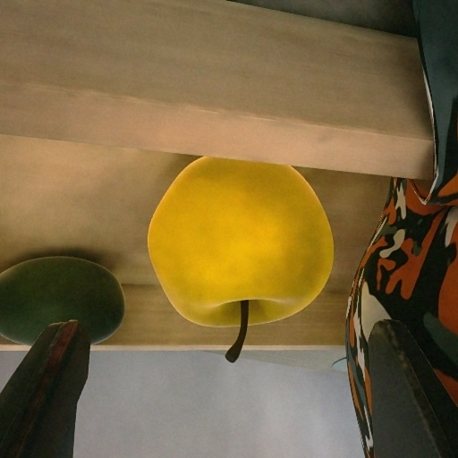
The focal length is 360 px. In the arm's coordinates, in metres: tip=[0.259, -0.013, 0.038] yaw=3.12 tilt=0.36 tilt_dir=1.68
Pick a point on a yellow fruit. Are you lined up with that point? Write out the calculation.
Yellow fruit: at (251, 267)
Where the gripper would land: (226, 283)
Error right in the image ≈ 0.009 m
Error up in the image ≈ 0.004 m
Image right, in the arm's axes = (cos(yaw), sin(yaw)) = (cos(3.12), sin(3.12)) = (-1.000, 0.022)
Image up, in the arm's axes = (-sin(yaw), cos(yaw)) = (-0.022, -1.000)
Move = error right × image right + error up × image up = 0.009 × (-1.000, 0.022) + 0.004 × (-0.022, -1.000) = (-0.009, -0.004) m
Target = tip + move = (0.259, -0.013) + (-0.009, -0.004) = (0.250, -0.017) m
Distance to move = √((-0.009)² + (-0.004)²) = 0.010 m
Lined up (within 0.02 m)? 0.010 < 0.02, so yes
